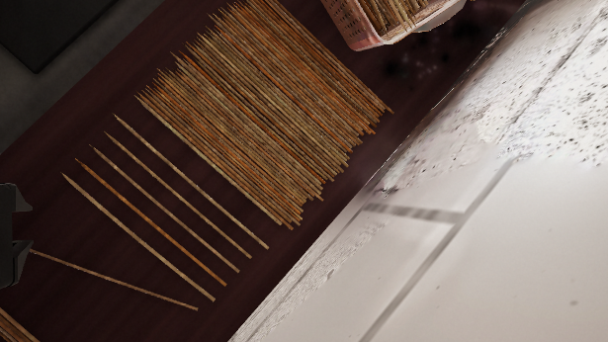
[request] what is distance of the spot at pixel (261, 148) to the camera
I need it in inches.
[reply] 20.3 inches
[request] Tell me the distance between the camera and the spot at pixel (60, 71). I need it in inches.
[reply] 25.1 inches
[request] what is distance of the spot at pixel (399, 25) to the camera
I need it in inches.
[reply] 21.7 inches
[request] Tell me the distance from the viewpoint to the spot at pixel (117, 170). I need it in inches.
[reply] 19.1 inches
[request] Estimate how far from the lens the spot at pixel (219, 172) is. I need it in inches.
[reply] 19.9 inches
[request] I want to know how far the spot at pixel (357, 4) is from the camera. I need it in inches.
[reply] 17.2 inches
